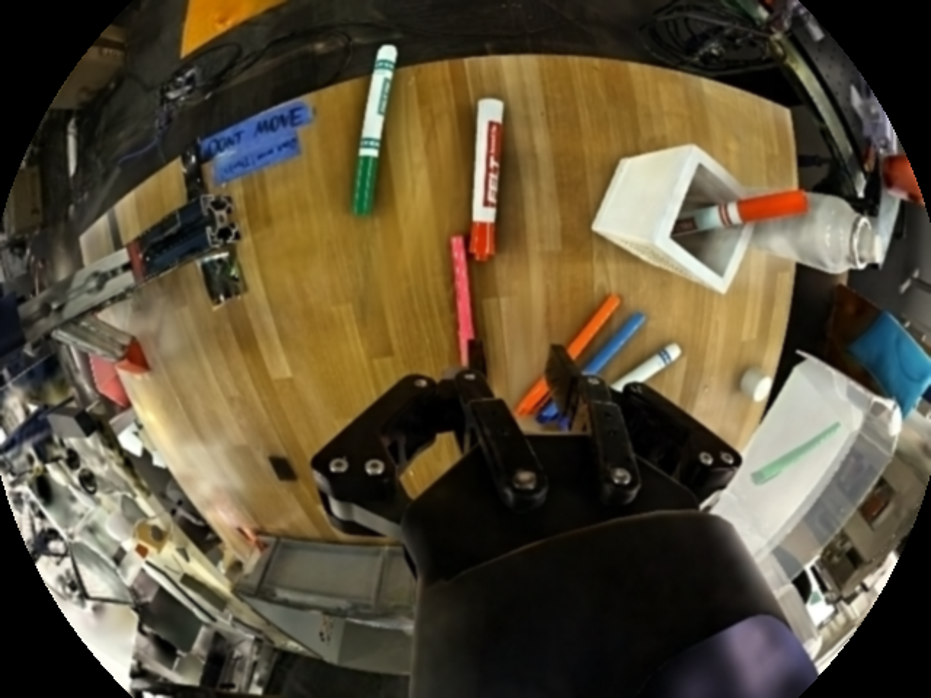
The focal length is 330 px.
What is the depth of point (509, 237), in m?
0.243
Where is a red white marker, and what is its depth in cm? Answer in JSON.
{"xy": [485, 181], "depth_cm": 21.0}
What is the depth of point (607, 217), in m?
0.214
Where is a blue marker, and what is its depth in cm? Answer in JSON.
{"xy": [617, 342], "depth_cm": 26.8}
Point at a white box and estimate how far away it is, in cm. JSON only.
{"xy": [716, 255], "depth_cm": 16.8}
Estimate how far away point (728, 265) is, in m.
0.155
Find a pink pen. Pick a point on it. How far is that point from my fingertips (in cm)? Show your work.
Where the fingertips would meet: pixel (511, 356), depth ≈ 17.3 cm
Pink pen: pixel (458, 272), depth ≈ 24.3 cm
Forward = object depth - fingertip depth = 24.3 - 17.3 = 7.0 cm
Right of the fingertips ≈ -2.9 cm
Down from the fingertips ≈ -6.1 cm
Straight-line distance = √(forward² + right² + down²) = √(7.0² + (-2.9)² + (-6.1)²) = 9.7 cm
